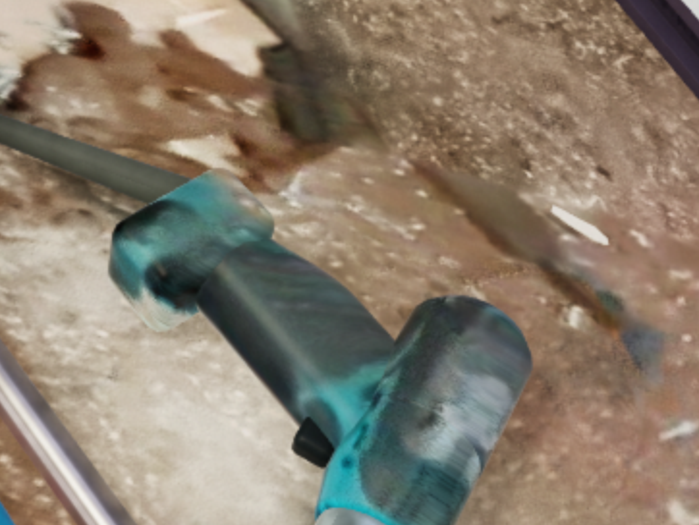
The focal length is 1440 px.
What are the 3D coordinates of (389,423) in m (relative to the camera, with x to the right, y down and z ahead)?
(0.016, 0.065, 0.587)

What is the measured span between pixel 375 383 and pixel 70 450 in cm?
12.9

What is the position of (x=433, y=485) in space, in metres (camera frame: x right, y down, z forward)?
(0.033, 0.088, 0.575)

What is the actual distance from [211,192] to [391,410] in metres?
0.132

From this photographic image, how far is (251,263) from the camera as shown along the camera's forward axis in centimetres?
63.2

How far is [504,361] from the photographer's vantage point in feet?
2.019

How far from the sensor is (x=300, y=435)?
60.4cm

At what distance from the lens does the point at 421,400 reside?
592 mm

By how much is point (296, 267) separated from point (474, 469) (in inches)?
4.72

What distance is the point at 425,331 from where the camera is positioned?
2.029 ft

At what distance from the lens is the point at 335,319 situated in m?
0.626

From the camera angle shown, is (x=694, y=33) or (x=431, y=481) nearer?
(x=431, y=481)

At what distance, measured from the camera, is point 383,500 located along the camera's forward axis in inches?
22.32

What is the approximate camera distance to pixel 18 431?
59.1 centimetres

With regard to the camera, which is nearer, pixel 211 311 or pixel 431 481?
pixel 431 481

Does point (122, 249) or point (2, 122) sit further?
point (2, 122)

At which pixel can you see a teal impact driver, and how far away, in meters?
[184,255], 0.623 meters
